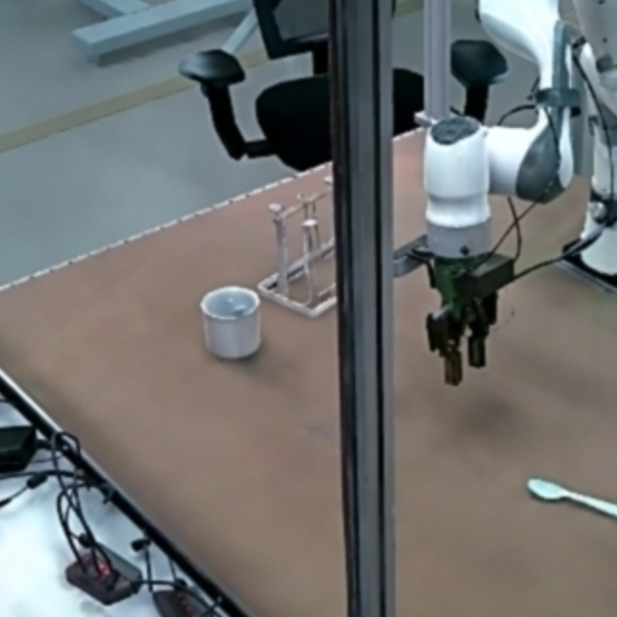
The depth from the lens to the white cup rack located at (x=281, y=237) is 247 centimetres.
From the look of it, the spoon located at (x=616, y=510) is 205 centimetres from the camera.
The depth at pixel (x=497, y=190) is 203 centimetres.
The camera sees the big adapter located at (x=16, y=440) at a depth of 221 centimetres.
